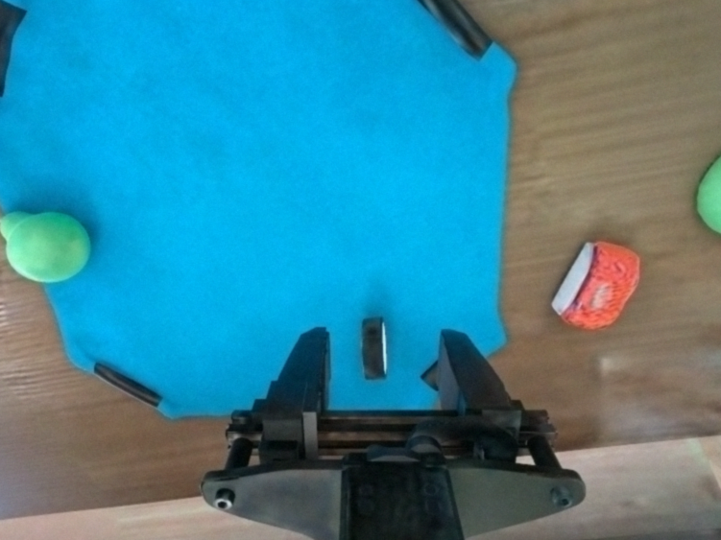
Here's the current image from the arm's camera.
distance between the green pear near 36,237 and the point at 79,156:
0.053 metres.
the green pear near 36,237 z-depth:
0.245 metres.
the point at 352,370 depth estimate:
0.328 metres.
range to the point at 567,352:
0.320 metres.
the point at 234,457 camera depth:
0.130 metres.
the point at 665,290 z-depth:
0.297 metres.
